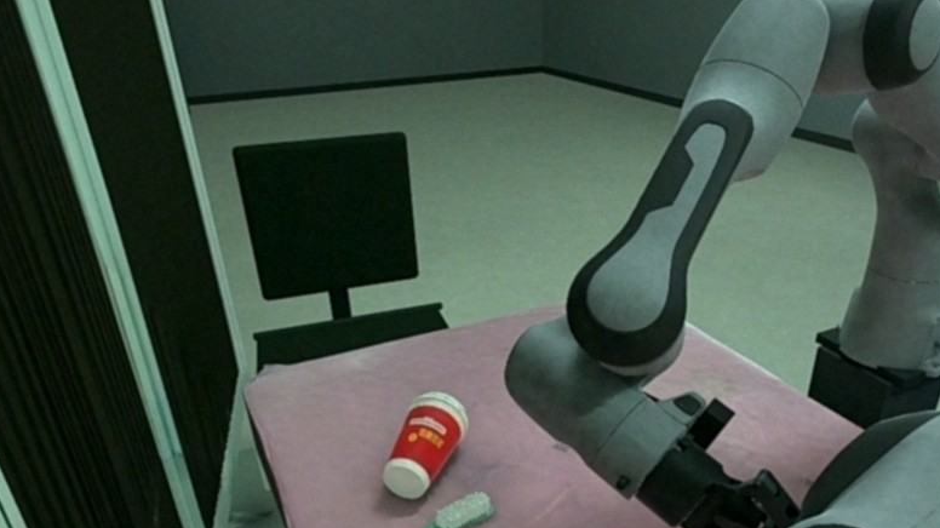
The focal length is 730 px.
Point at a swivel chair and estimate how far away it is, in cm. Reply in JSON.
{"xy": [343, 225], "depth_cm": 178.8}
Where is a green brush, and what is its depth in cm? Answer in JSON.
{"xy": [445, 522], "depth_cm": 81.2}
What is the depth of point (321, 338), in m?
1.823
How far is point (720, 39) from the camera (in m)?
0.700
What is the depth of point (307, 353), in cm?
175.8
